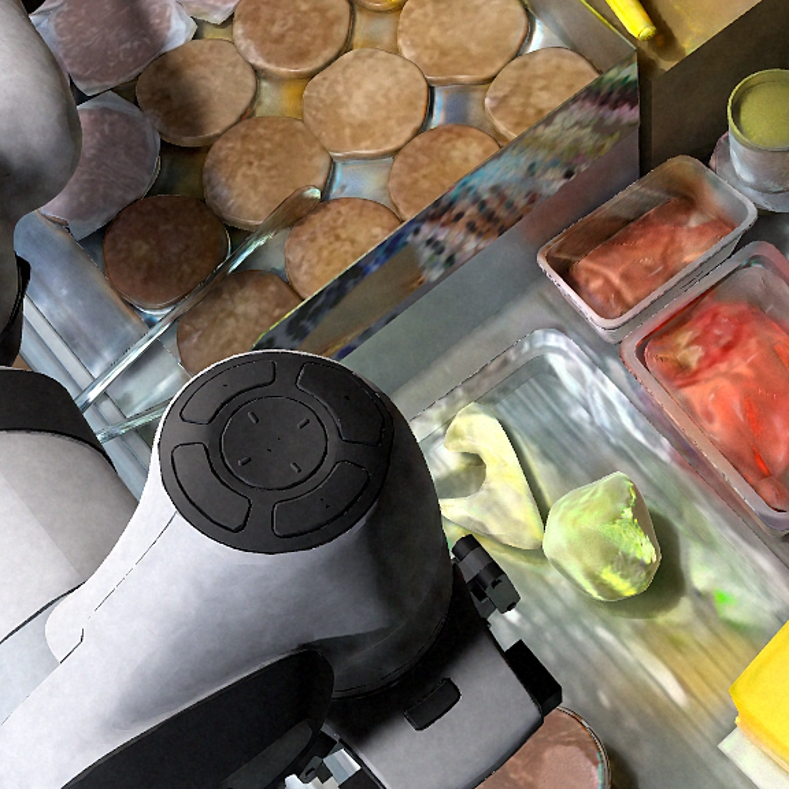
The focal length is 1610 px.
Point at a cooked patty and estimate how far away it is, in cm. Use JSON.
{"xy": [366, 118], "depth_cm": 127.2}
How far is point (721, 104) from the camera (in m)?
1.357
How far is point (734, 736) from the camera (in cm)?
118.5
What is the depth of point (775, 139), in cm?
129.3
